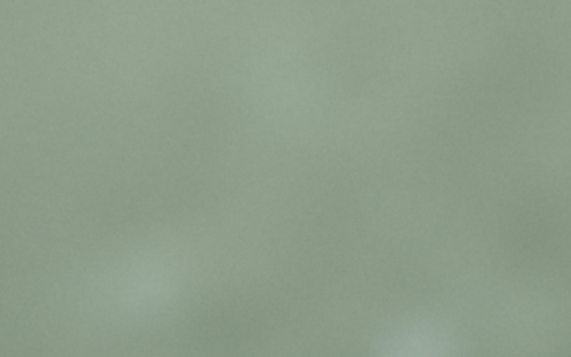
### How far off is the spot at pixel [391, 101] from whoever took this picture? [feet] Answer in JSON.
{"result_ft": 11.1}

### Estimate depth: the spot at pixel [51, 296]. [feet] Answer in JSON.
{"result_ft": 11.0}

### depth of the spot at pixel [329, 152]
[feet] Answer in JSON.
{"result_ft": 11.1}

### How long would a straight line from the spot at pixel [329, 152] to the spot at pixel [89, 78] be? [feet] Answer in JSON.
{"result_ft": 1.0}

